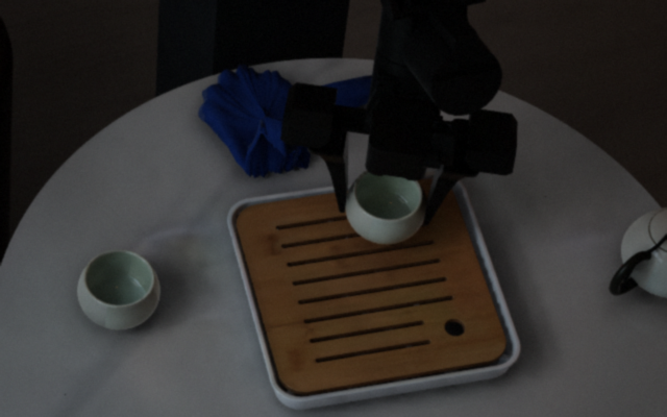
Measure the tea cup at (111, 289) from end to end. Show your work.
True size ≈ 6.6 cm
Endpoints: (77, 289), (160, 289)
Size in the image = 160 − 77 = 83 px
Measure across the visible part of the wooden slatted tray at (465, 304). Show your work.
True size ≈ 18.9 cm
Endpoints: (257, 303), (480, 265)
Size in the image = √((480 − 257)² + (303 − 265)²) = 226 px
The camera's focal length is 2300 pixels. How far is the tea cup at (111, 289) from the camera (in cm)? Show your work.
Depth = focal length × true size ÷ size in the image = 2300 × 6.6 ÷ 83 = 182.9 cm
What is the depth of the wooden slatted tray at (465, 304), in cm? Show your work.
Depth = focal length × true size ÷ size in the image = 2300 × 18.9 ÷ 226 = 192.3 cm
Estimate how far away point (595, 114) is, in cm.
302.8
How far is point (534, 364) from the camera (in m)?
1.873
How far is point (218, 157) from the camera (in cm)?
197.6
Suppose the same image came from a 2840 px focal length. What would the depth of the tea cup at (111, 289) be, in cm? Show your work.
Depth = focal length × true size ÷ size in the image = 2840 × 6.6 ÷ 83 = 225.8 cm
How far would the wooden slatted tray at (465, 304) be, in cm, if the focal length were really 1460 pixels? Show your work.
Depth = focal length × true size ÷ size in the image = 1460 × 18.9 ÷ 226 = 122.1 cm
